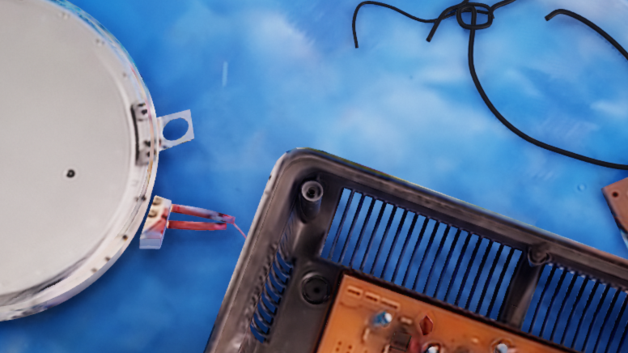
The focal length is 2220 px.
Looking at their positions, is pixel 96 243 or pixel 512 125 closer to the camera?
pixel 96 243

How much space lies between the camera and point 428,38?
1281 mm

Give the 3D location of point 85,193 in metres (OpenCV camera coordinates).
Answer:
(-0.123, 0.009, 1.198)

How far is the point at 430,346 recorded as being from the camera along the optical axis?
1208mm

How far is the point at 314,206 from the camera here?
120.8 cm

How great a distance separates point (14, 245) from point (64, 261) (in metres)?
0.028

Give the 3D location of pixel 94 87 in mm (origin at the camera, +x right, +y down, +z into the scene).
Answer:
(-121, -49, 1220)

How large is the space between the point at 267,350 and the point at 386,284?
0.077 metres

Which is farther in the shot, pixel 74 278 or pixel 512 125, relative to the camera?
pixel 512 125

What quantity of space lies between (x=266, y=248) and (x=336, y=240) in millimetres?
55

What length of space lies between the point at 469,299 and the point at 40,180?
243mm

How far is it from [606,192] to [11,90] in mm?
338

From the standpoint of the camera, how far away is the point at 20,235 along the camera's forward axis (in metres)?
1.187

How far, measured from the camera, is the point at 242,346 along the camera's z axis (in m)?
1.174

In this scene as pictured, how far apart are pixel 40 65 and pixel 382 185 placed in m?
0.199

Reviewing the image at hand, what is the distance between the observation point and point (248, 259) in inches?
46.43

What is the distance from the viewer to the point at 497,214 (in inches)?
47.32

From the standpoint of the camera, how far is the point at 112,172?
1.204 meters

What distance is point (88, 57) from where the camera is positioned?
1226 mm

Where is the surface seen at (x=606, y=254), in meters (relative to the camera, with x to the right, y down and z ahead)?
(0.158, 0.042, 1.200)
